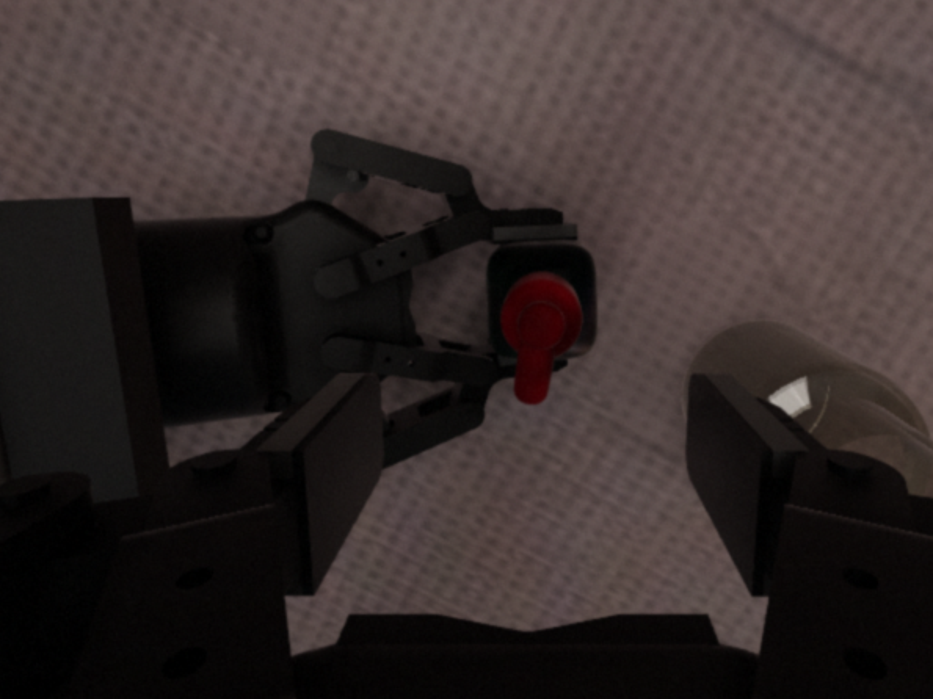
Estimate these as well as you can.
Q1. In the wrist view, how should the gripper be shifted to sit in line with the spot at 918,49?
A1. Right: 173 mm, up: 107 mm.

Q2. Which side of the fingers is the spot at 651,544 on, and how far over?
A2. Right: 60 mm.

Q3. Compute the distance between the fingertips and the spot at 497,340.
A3. 105 mm.

